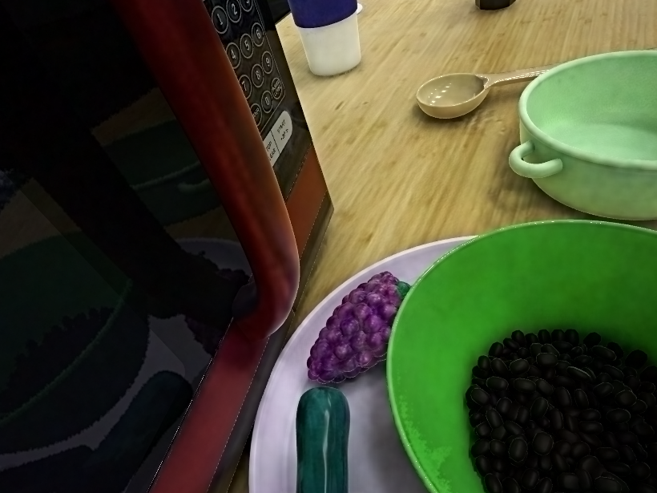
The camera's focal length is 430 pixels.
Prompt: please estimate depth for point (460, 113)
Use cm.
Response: 41.2

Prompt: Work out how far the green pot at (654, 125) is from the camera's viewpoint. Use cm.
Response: 34.7

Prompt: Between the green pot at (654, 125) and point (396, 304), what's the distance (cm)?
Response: 28.7

